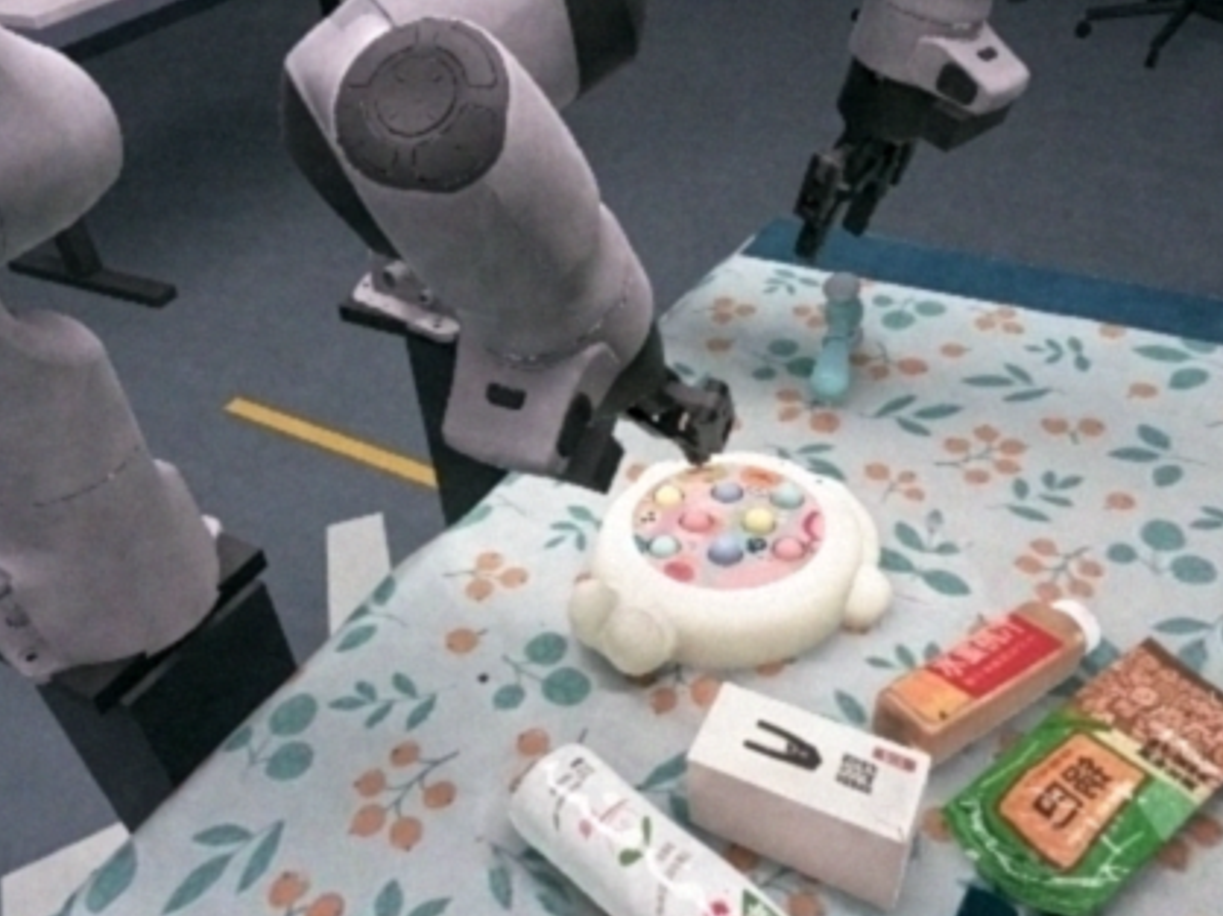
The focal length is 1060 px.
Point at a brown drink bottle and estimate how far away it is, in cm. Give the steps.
Pixel: (1037, 665)
Endpoints: (955, 647), (1003, 721)
Apparent size = sqrt((1003 - 955)^2 + (721 - 647)^2) = 88 px
True size ≈ 5.4 cm
Depth = focal length * true size / apparent size = 1060 * 5.4 / 88 = 65.0 cm
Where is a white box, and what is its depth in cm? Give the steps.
Pixel: (811, 768)
Endpoints: (687, 752), (915, 835)
Apparent size = sqrt((915 - 687)^2 + (835 - 752)^2) = 243 px
True size ≈ 12.9 cm
Depth = focal length * true size / apparent size = 1060 * 12.9 / 243 = 56.3 cm
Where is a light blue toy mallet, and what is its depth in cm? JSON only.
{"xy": [847, 332], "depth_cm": 97.8}
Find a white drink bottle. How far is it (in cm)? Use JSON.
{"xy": [694, 908], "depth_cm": 53.5}
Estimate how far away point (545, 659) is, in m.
0.750
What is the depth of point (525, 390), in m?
0.503
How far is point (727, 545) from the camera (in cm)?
73.3
